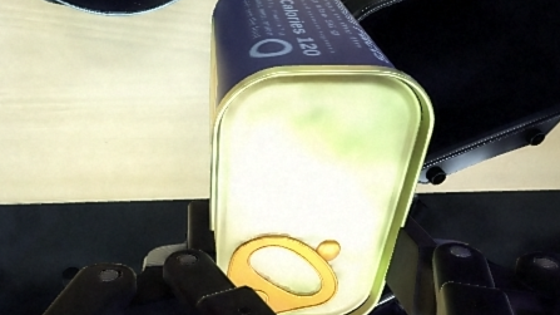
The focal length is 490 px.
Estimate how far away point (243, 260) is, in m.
0.15
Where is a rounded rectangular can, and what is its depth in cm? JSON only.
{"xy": [323, 205], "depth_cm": 14.1}
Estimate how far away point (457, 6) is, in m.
0.41
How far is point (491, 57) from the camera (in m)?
0.36
